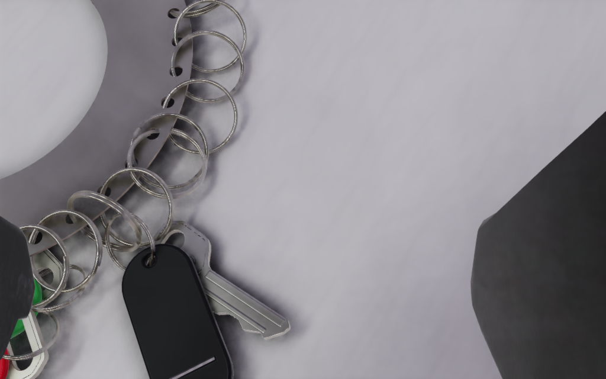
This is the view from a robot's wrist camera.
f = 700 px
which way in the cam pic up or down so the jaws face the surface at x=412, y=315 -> down
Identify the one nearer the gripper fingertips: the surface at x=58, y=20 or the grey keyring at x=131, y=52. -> the grey keyring
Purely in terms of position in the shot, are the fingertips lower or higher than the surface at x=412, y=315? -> higher
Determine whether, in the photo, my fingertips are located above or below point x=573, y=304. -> above
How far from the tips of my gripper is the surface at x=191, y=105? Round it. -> 13 centimeters
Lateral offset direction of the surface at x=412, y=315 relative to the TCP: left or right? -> right
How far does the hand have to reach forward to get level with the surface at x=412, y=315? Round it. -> 7 centimeters
